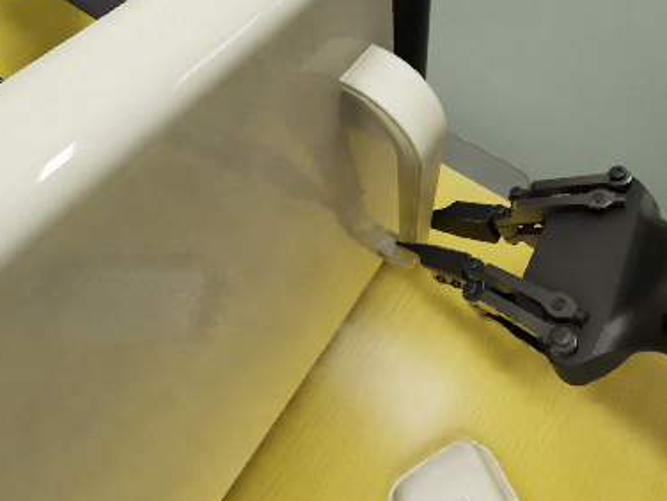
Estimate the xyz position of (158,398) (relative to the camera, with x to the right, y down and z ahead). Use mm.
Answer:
(-53, 47, 129)

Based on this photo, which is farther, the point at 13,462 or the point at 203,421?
the point at 203,421

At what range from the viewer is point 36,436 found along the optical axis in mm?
97

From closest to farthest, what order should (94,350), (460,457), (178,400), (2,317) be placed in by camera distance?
(2,317) → (94,350) → (178,400) → (460,457)

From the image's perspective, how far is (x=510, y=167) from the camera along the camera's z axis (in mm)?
823

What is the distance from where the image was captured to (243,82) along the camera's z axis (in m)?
0.083

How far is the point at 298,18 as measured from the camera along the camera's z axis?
84 millimetres

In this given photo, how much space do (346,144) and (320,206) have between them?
0.094 feet

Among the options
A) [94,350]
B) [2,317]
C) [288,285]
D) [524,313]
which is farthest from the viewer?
[288,285]

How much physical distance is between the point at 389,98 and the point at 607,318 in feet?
0.360

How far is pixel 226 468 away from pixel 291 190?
0.190 m

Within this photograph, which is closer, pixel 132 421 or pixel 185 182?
pixel 185 182

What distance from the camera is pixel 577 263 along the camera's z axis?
4.71 inches

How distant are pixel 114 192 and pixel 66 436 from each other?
0.225 feet

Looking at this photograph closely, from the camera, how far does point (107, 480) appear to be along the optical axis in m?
0.132

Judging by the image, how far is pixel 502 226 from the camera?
0.161 m

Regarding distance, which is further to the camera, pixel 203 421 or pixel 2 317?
pixel 203 421

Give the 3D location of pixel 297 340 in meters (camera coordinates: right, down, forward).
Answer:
(-0.016, 0.051, 0.213)

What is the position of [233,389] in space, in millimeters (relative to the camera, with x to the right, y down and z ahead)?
(-41, 62, 175)

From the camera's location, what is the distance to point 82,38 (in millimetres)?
82

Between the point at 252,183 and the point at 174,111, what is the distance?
0.032 metres

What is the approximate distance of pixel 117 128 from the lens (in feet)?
0.236

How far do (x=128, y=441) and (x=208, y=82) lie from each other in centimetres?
11.6
